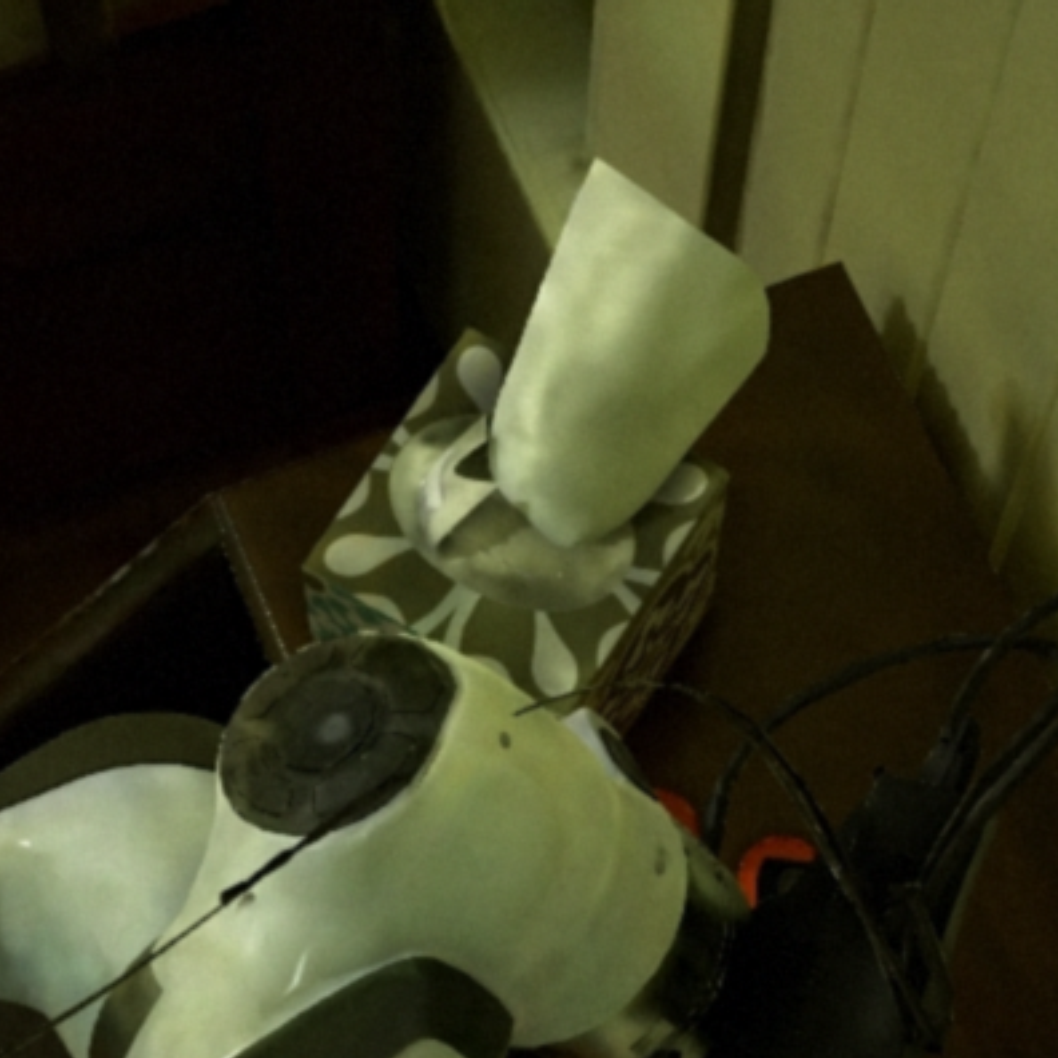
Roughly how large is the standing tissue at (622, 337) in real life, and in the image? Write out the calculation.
Real size ≈ 11.6 cm
Endpoints: (507, 499), (699, 229)
Apparent size = √((699 − 507)² + (499 − 229)²) = 331 px
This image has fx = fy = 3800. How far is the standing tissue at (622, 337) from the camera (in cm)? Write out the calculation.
Distance from the camera = focal length × real size ÷ apparent size = 3800 × 11.6 ÷ 331 = 133.2 cm
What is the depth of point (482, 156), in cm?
227.8
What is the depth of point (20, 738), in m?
1.609
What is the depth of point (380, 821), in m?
1.043
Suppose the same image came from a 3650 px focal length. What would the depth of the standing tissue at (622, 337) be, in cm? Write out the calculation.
Distance from the camera = focal length × real size ÷ apparent size = 3650 × 11.6 ÷ 331 = 127.9 cm
